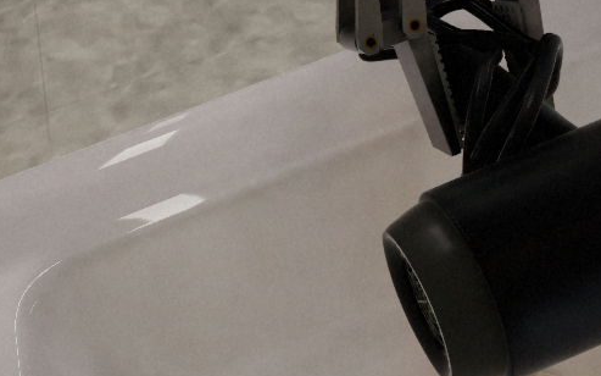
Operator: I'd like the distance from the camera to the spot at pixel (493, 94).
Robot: 33.4 centimeters
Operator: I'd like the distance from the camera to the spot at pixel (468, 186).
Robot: 27.0 centimeters
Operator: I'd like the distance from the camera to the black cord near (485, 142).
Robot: 31.2 centimeters
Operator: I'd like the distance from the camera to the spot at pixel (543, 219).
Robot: 25.2 centimeters
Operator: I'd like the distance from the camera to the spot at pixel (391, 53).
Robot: 39.1 centimeters
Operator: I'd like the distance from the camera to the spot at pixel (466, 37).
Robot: 34.4 centimeters
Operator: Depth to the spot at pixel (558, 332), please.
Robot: 25.4 centimeters
